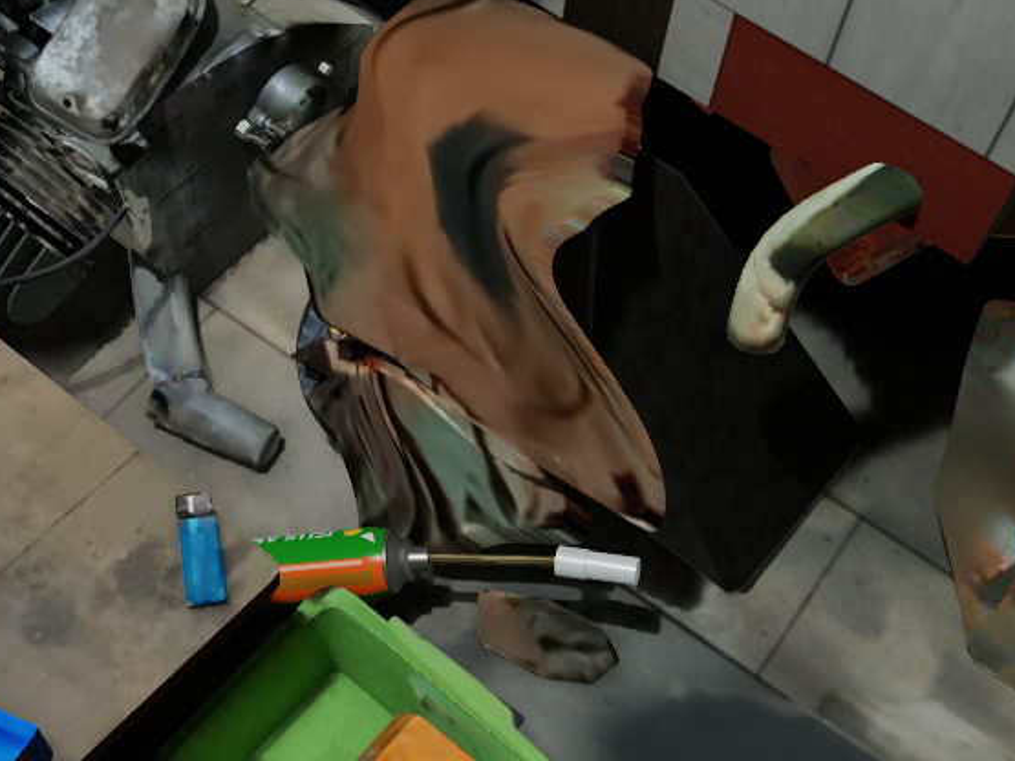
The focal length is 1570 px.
I'd like to know the width of the flat brownish scrap at pixel [564, 652]. Answer in mm.
56mm

How big is the flat brownish scrap at pixel [564, 652] along its longest side? Answer in mm.
114mm

Tell which is farther away: the flat brownish scrap at pixel [564, 652] or the brown cloth.
the flat brownish scrap

